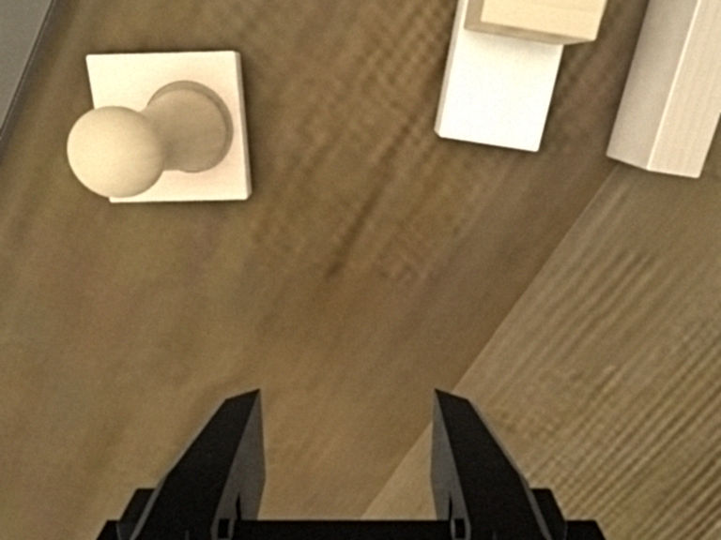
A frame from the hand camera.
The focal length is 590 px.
Operator: The spot at [472, 79] — depth?
Robot: The depth is 6.7 in.
Operator: Check which of the spot at [14, 351] and the spot at [530, 45] is farther from the camera.
Robot: The spot at [14, 351], by depth.
Operator: Camera distance of the flat white block @ [489, 97]?
Robot: Close to 6.7 in.
Operator: Which one is closer to the lens, the spot at [87, 488] or the wooden pawn @ [191, 133], in this image?
Robot: The wooden pawn @ [191, 133] sits closer.
Operator: Is the spot at [54, 6] or is the spot at [408, 402] the farther one from the camera?
Robot: The spot at [408, 402] is deeper.
Operator: Tell me how far it is between the flat white block @ [489, 97] and the spot at [408, 402].
Robot: ~4.5 in
Operator: please estimate depth for the spot at [620, 416]
Robot: Roughly 8.7 in from the viewpoint.
Operator: Based on this photo, what's the distance between the spot at [14, 351] and the wooden pawn @ [191, 133]?
Robot: 4.8 in
